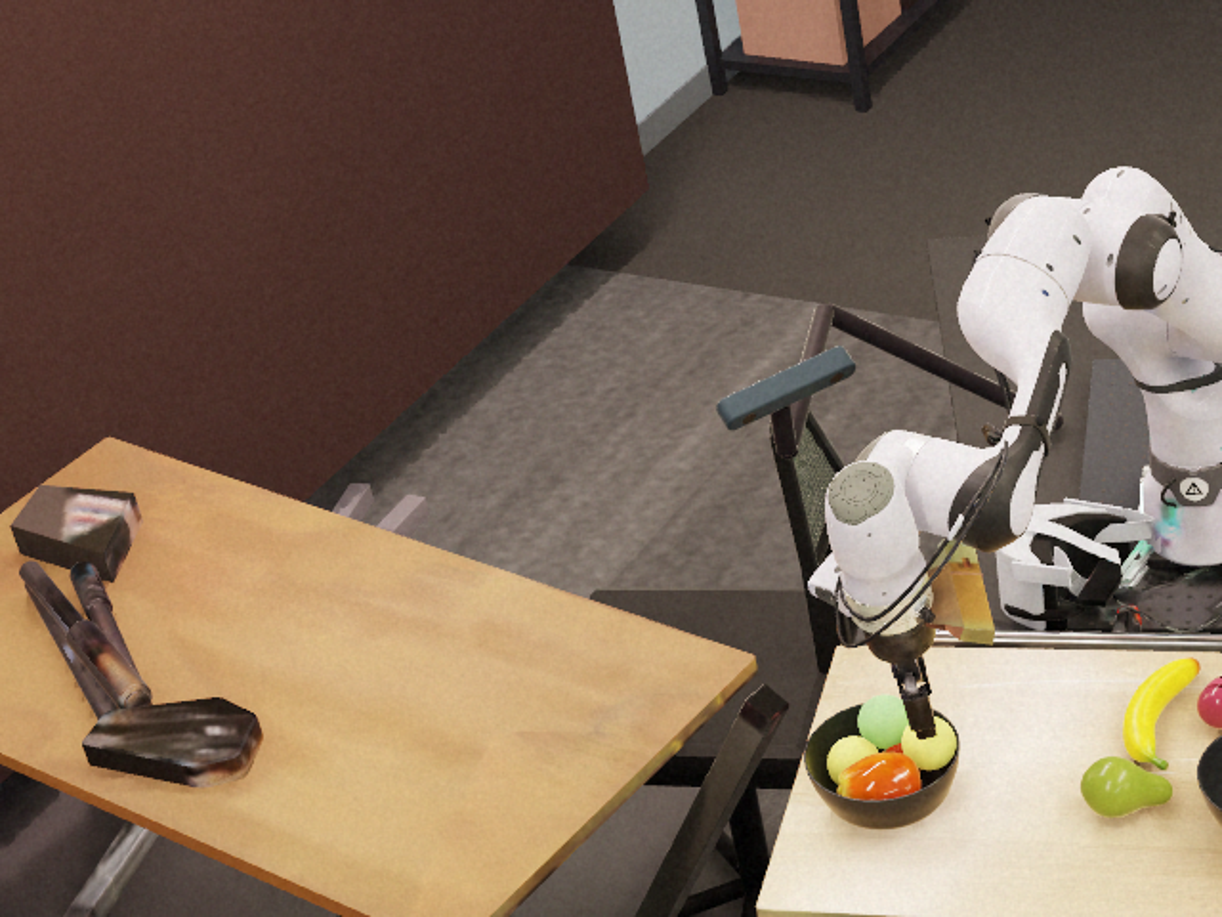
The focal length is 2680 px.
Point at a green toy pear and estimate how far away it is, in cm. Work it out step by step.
Location: (1102, 795)
Edge pixels: (1080, 787), (1171, 787)
Span in the image = 1171 - 1080 = 91 px
Real span ≈ 9.8 cm
Depth = focal length · real span / span in the image = 2680 · 9.8 / 91 = 288.6 cm
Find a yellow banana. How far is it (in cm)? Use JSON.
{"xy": [1146, 698], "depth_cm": 295.3}
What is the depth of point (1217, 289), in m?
3.13
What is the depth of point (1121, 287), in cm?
289.5
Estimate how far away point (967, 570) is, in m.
2.79
